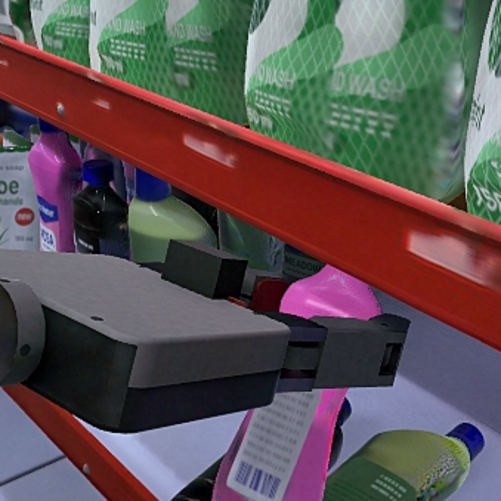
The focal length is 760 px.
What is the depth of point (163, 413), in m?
0.317
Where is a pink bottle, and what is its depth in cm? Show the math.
Location: (253, 482)
Endpoints: (229, 447), (326, 470)
Size in the image = √((326 − 229)² + (470 − 447)²) = 100 px
Physical size ≈ 7.2 cm
Distance = focal length × physical size ÷ size in the image = 760 × 7.2 ÷ 100 = 54.7 cm
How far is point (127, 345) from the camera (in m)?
0.298
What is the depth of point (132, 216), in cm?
70.2
